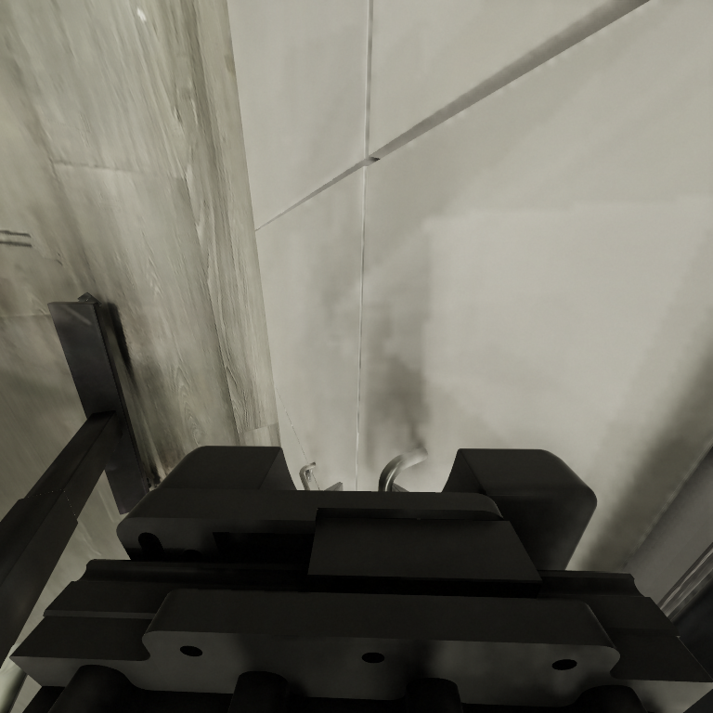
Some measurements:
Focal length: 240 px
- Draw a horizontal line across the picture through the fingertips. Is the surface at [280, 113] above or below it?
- Above.
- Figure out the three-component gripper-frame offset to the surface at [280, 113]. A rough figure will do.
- 10 centimetres left, 28 centimetres up and 25 centimetres forward.
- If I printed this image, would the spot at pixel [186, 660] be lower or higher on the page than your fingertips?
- Lower.
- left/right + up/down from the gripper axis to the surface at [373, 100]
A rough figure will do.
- 0 centimetres right and 21 centimetres up.
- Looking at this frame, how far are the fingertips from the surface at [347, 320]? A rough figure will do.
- 12 centimetres.
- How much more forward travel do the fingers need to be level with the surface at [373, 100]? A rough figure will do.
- 7 centimetres.
